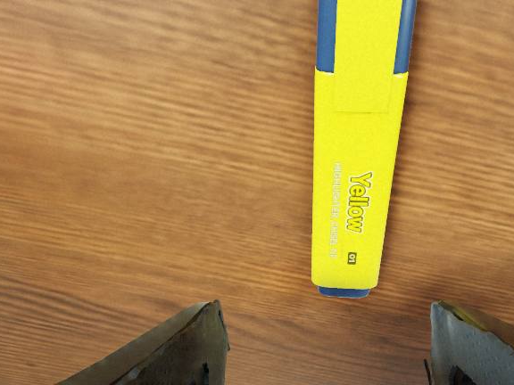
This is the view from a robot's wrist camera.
How far is the yellow highlighter at (360, 148) from the tool's pointing line, up or down, in the wrist camera image (mm)?
29 mm up
How far must you still advance to be level with the yellow highlighter at (360, 148) (mm)?
39 mm
How far is pixel (284, 254) from where the fingertips are (mm)?
69 mm
how far should the hand go to the side and up or down to be in front of pixel (87, 356)
Give it in mm.
110 mm to the left, 83 mm down
Does the end effector need a leftward or rightward shift to align with the yellow highlighter at (360, 148)?
Right
Fingertips: closer than 250 mm to pixel (9, 299)? Reply YES or NO.
YES
What is the depth gap between the gripper fingertips and pixel (87, 356), along the approach direction only (mm)?
84 mm
